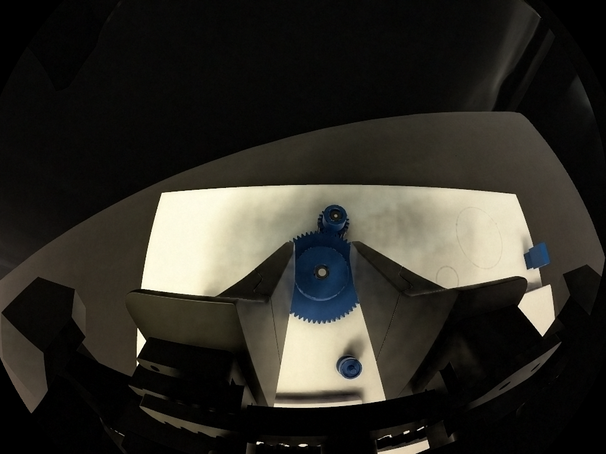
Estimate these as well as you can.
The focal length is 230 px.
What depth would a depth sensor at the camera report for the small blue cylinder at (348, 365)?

0.116 meters

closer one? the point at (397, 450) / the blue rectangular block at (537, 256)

The point at (397, 450)

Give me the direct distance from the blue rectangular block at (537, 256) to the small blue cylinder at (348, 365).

0.204 meters

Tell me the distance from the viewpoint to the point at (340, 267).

0.134 meters

